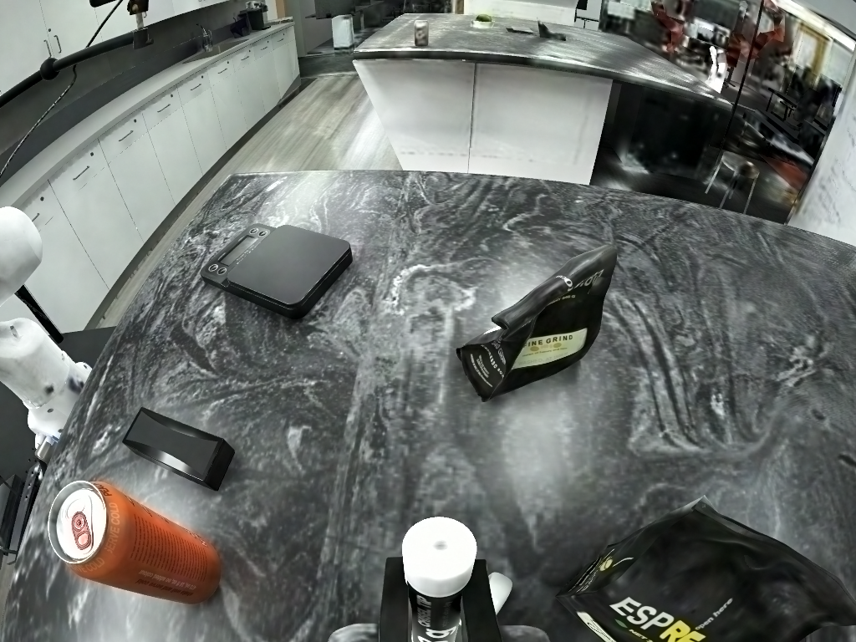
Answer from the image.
Query: Lining up with the orange can located at (142, 553) — what's the left/right and up/down move for the gripper, in metres?
Result: 0.178 m left, 0.073 m down
Query: What's the forward offset of the black kitchen scale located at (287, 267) from the fingertips along the tool axis, in metres?
Result: 0.399 m
Query: How close are the fingertips to the black packet located at (540, 333), distance-wise, in metres?
Result: 0.286 m
Query: The gripper should point straight at the black kitchen scale. How far must it move in each in-plane direction, in metres?
Result: 0.179 m left, 0.101 m up
Query: Determine the left-right offset of the black rectangular block from the fingertips. [metres]
Result: 0.259 m left
Query: Advance the TCP 0.03 m along its approach direction: would it remain short of the orange can located at (142, 553)?
Result: yes
Query: tcp to the black rectangular block along the approach axis, how far
[metres]
Result: 0.219 m
